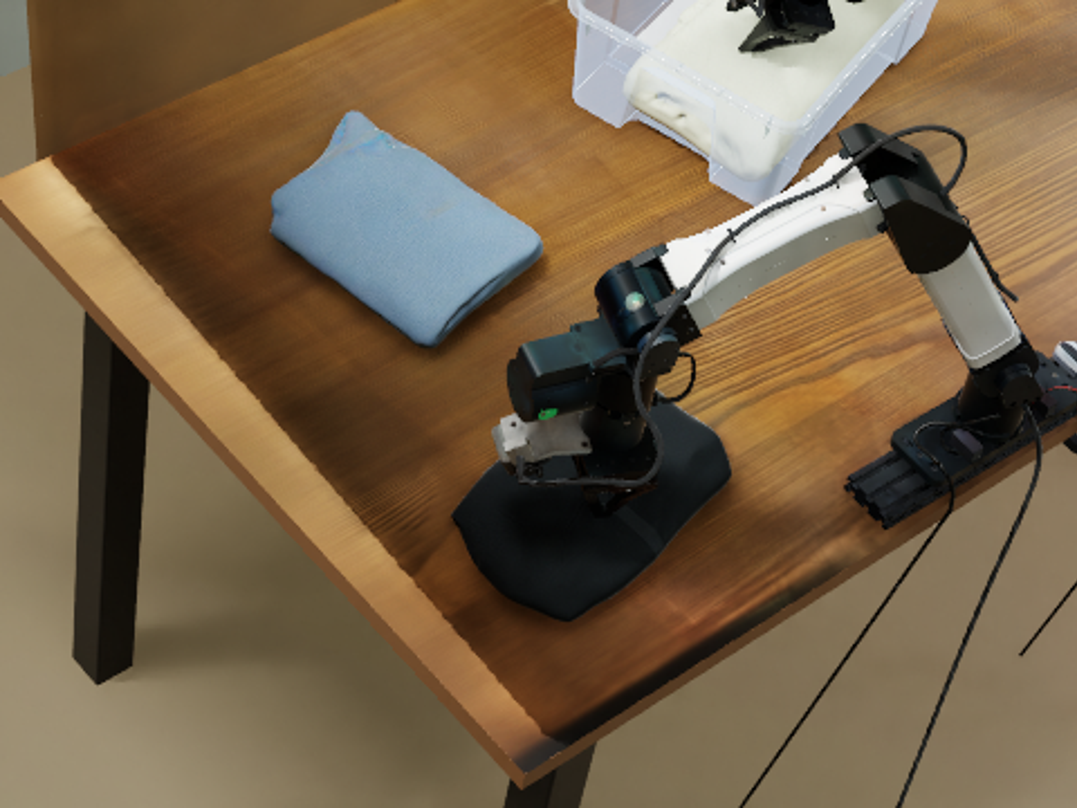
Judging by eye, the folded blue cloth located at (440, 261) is 2.98 m from the camera.
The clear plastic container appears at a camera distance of 3.11 m.
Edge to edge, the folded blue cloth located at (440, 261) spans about 0.22 m.
